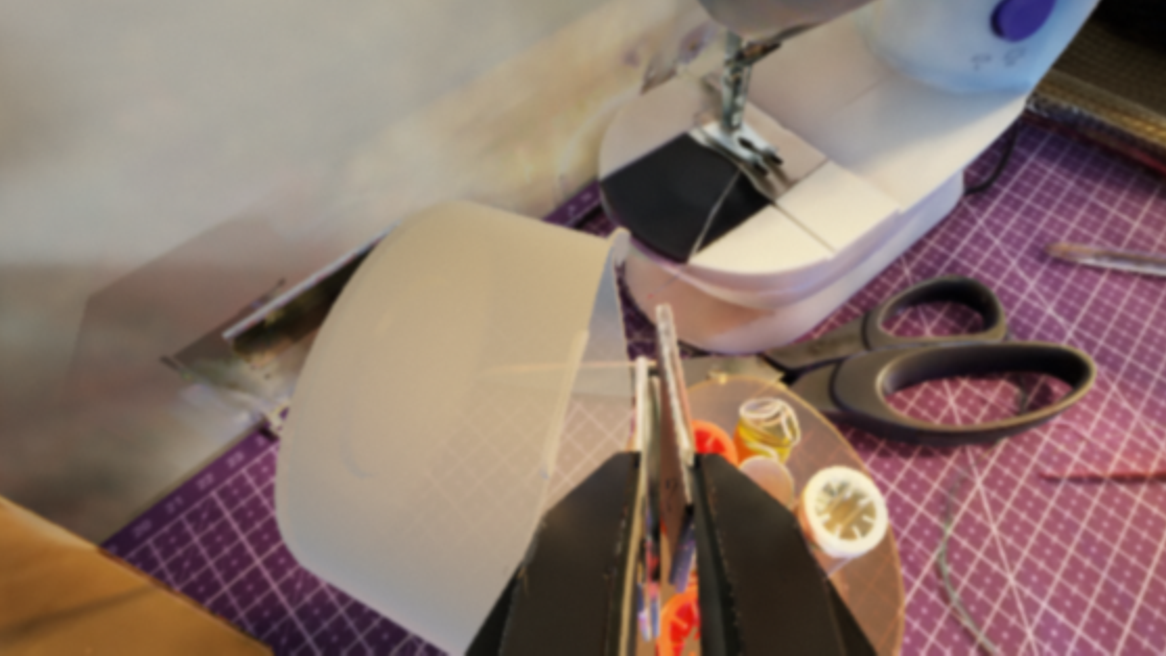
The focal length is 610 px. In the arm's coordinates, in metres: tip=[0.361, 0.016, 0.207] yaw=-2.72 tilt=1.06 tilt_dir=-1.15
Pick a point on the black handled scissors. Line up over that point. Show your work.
Black handled scissors: pixel (838, 370)
Where the gripper would land: (661, 598)
Error right in the picture ≈ 0.061 m
Error up in the picture ≈ 0.067 m
Picture right, in the arm's axes = (cos(yaw), sin(yaw)) = (cos(-2.72), sin(-2.72)) = (-0.912, -0.409)
Picture up, in the arm's axes = (-sin(yaw), cos(yaw)) = (0.409, -0.912)
Move = error right × picture right + error up × picture up = 0.061 × (-0.912, -0.409) + 0.067 × (0.409, -0.912) = (-0.028, -0.086) m
New position = tip + move = (0.361, 0.016) + (-0.028, -0.086) = (0.333, -0.070) m
Length of the move = √((-0.028)² + (-0.086)²) = 0.090 m
Lined up to begin with (within 0.02 m)? 0.090 ≥ 0.02, so no
